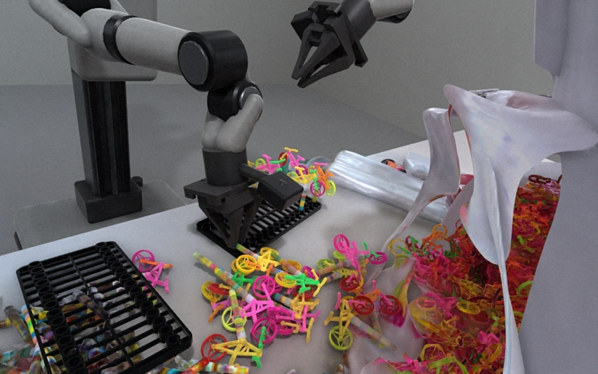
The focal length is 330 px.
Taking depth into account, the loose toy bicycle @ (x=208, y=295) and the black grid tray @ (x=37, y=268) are twenty centimetres apart.
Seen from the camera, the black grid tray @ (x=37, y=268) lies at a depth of thirty-eight centimetres.
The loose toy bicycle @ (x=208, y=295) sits thirty-nine centimetres from the camera.
